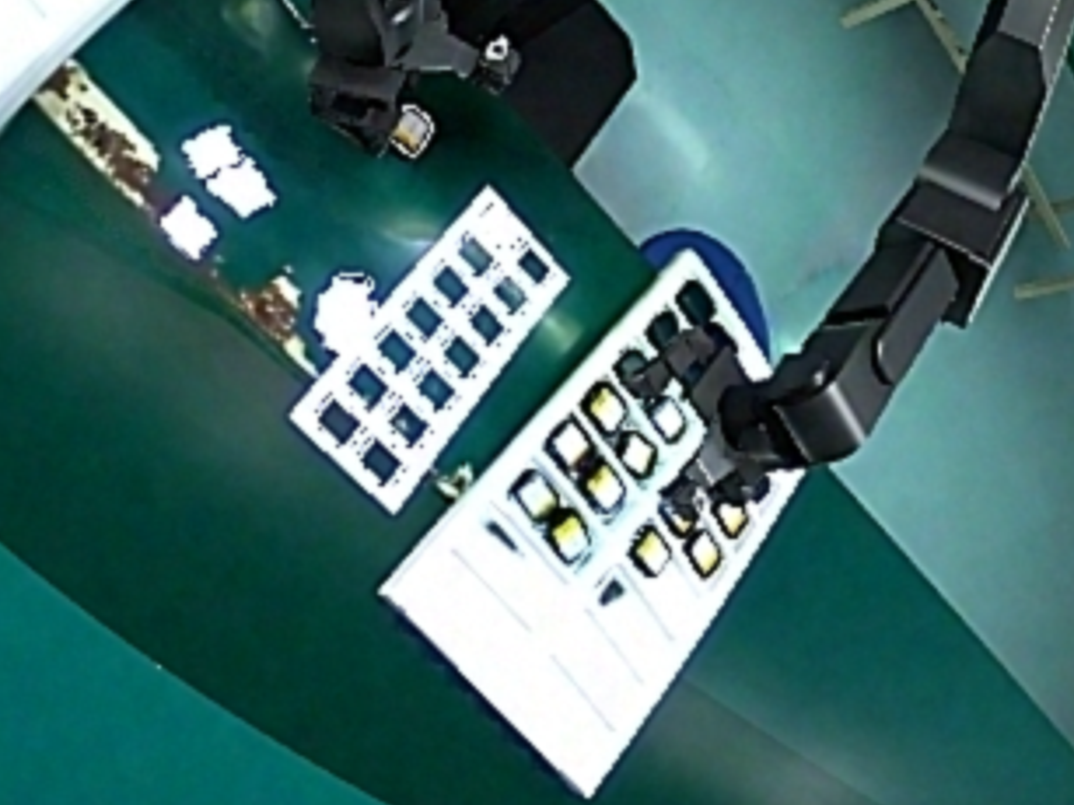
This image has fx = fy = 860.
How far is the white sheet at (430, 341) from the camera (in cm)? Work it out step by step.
Real size ≈ 11.6 cm
Opposite edges: (384, 302), (485, 388)
Size in pixels = √((485 − 384)² + (388 − 302)²) = 133 px
Depth = focal length × real size ÷ size in pixels = 860 × 11.6 ÷ 133 = 75.0 cm
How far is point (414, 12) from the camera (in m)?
0.540
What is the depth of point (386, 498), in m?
0.661
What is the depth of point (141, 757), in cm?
49.7
